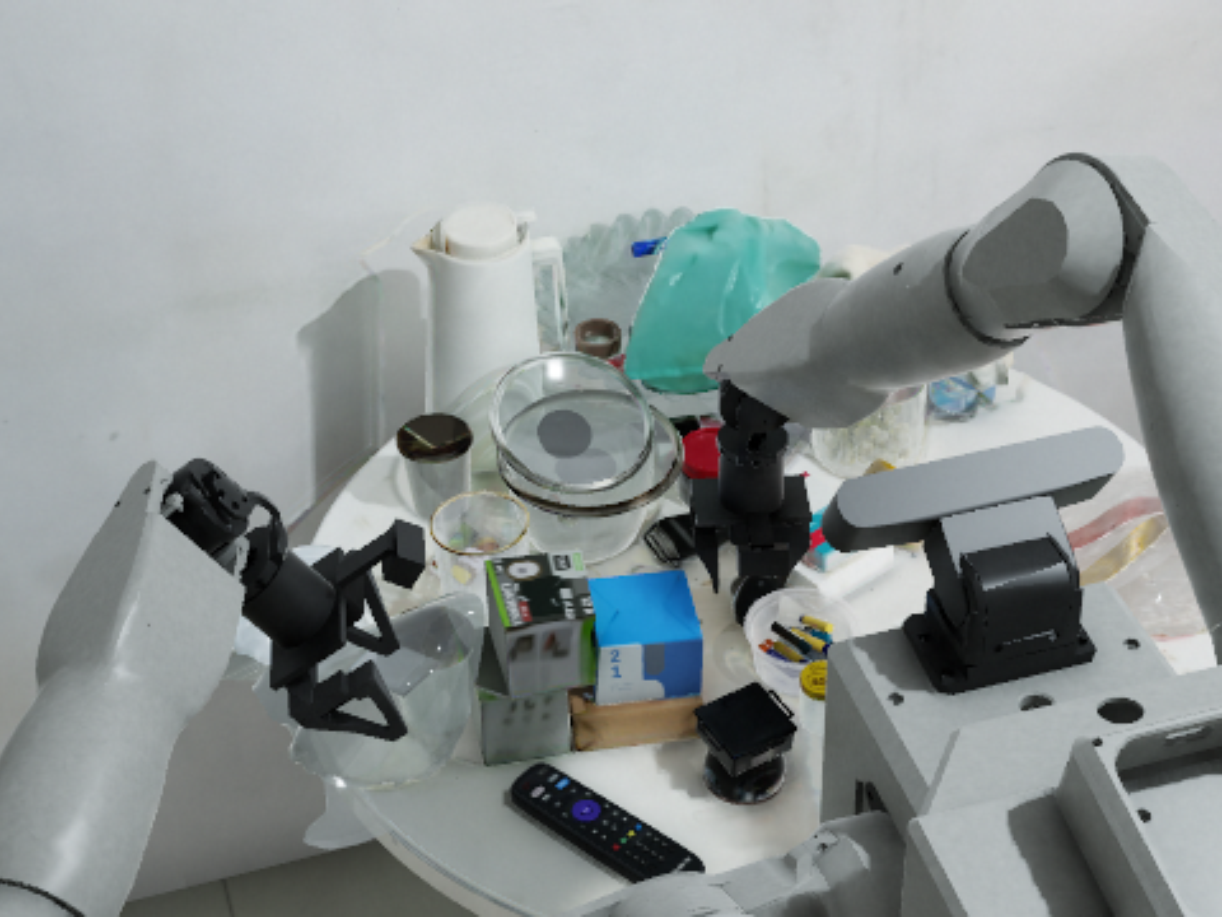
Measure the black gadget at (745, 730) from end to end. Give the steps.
Physical size ≈ 9.8 cm
Opposite edges: (739, 688), (757, 804)
Size in pixels = √((757 − 739)² + (804 − 688)²) = 117 px
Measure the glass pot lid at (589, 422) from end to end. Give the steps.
Physical size ≈ 15.7 cm
Opposite edges: (488, 422), (654, 422)
Size in pixels = 654 − 488 = 166 px
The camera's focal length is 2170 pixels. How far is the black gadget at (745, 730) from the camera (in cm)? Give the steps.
Depth = focal length × physical size ÷ size in pixels = 2170 × 9.8 ÷ 117 = 181.8 cm
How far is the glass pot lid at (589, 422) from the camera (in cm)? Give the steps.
Depth = focal length × physical size ÷ size in pixels = 2170 × 15.7 ÷ 166 = 205.2 cm
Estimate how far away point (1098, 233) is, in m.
1.421
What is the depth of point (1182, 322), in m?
1.371
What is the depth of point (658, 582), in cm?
188.2
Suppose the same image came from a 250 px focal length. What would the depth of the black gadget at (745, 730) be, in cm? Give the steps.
Depth = focal length × physical size ÷ size in pixels = 250 × 9.8 ÷ 117 = 20.9 cm
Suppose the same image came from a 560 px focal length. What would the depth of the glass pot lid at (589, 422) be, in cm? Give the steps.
Depth = focal length × physical size ÷ size in pixels = 560 × 15.7 ÷ 166 = 53.0 cm
